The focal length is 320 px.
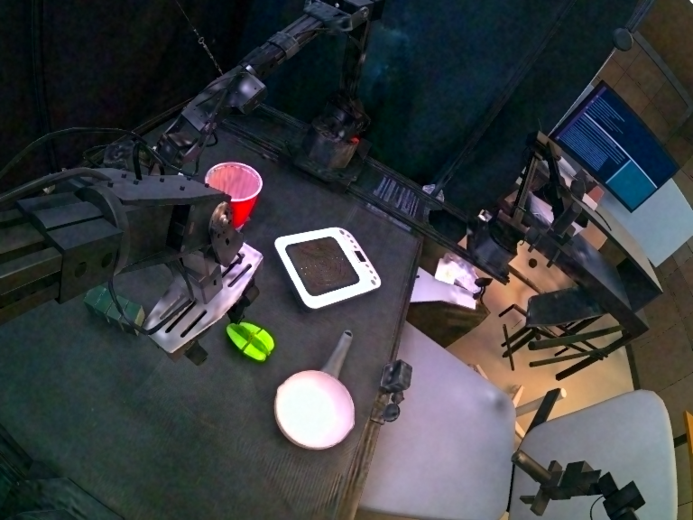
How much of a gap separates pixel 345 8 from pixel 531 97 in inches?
22.34

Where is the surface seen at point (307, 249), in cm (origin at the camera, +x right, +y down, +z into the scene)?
(-7.2, -1.9, 59.3)

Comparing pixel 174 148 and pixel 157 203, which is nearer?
pixel 157 203

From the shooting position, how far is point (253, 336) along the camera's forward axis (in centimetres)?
45.5

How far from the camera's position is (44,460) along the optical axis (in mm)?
234

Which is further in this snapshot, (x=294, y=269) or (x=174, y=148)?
(x=294, y=269)

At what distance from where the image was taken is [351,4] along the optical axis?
39.3cm

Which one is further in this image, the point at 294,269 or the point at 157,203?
the point at 294,269

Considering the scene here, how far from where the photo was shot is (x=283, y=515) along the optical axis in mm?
338

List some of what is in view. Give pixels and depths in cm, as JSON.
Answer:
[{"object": "green starfruit", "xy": [243, 339], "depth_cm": 44.5}, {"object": "papers", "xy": [444, 265], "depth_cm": 100.7}, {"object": "white sheet", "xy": [446, 291], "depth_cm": 95.2}, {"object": "pan", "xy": [301, 403], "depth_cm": 44.9}, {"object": "white stove", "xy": [334, 261], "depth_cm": 60.1}]

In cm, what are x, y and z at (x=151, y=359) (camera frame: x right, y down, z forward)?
(-28.3, 14.4, 39.6)

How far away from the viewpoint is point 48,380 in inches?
11.78

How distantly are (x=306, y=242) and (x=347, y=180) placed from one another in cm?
24.0

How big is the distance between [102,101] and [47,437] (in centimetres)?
61.2

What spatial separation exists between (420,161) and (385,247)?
0.35 m

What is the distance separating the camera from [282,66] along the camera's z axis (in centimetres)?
80.9

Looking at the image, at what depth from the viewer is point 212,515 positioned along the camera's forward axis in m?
0.30

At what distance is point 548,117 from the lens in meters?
0.75
